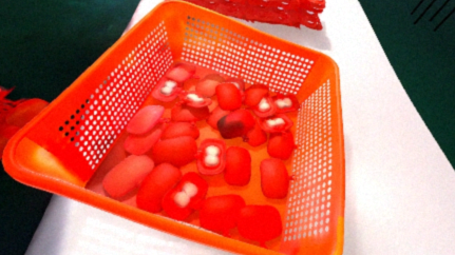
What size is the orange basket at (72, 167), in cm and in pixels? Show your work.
True size ≈ 27.6 cm
Edges: (74, 82), (345, 176)
Size in pixels = √((345 − 74)² + (176 − 82)²) = 287 px
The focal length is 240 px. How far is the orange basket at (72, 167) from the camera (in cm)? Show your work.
Distance from the camera = focal length × true size / size in pixels = 240 × 27.6 / 287 = 23.1 cm
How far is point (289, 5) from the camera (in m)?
0.497
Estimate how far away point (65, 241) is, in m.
0.229
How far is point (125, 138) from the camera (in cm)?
30.2
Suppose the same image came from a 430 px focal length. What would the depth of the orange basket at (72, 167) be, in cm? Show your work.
Distance from the camera = focal length × true size / size in pixels = 430 × 27.6 / 287 = 41.4 cm
